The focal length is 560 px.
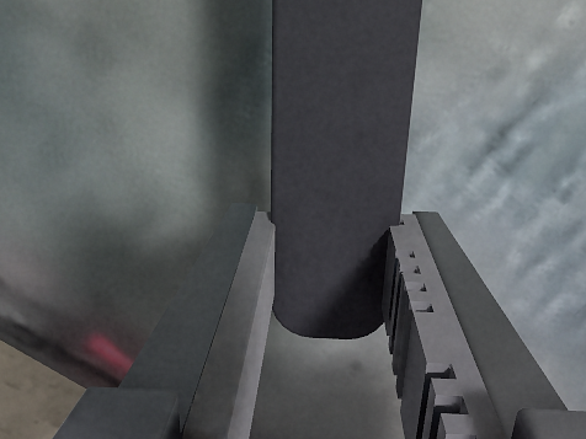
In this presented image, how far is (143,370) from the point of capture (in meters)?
0.043

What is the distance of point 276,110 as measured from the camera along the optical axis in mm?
68

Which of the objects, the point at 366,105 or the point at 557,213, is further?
the point at 557,213

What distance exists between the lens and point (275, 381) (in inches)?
6.42

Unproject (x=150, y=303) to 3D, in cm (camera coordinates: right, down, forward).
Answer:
(-4.0, 2.4, 15.6)

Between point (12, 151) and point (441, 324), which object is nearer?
point (441, 324)

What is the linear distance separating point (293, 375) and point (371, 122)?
11.1cm

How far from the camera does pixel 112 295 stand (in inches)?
6.14

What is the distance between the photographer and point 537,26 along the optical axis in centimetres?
12.5

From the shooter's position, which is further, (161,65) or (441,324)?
(161,65)

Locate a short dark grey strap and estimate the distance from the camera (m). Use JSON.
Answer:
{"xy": [339, 76], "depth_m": 0.066}

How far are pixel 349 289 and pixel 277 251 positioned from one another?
11 millimetres

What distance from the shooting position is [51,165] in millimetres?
143

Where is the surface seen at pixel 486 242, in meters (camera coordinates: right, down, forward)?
(0.051, 0.006, 0.144)

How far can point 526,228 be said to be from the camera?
0.464ft

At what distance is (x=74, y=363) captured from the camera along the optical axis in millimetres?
165

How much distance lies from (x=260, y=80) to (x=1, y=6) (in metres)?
0.061

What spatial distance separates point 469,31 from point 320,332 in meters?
0.084
